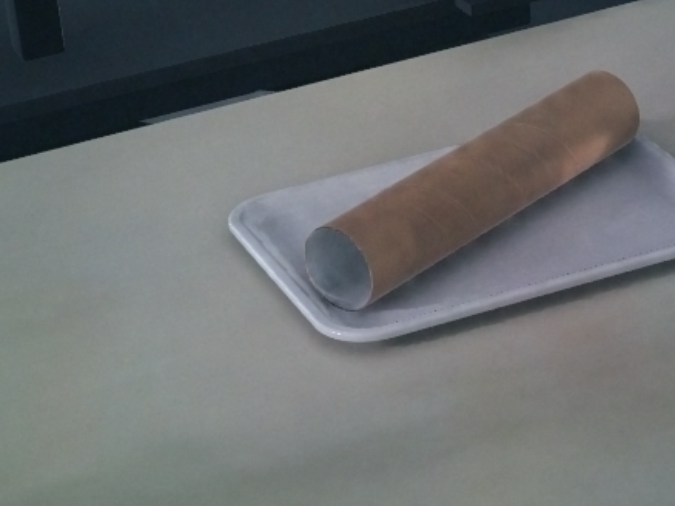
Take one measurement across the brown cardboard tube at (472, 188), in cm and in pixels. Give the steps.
Actual span ≈ 4.9 cm
Edge pixels: (451, 151), (494, 226)
Span in the image = √((494 − 451)² + (226 − 151)²) = 86 px
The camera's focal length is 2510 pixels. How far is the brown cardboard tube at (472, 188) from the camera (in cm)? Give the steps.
Distance = focal length × actual span / span in the image = 2510 × 4.9 / 86 = 143.0 cm
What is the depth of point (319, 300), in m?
1.39
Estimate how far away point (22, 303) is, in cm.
142.1
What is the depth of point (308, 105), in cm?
164.4
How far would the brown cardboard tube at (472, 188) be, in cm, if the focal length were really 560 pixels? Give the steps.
Distance = focal length × actual span / span in the image = 560 × 4.9 / 86 = 31.9 cm
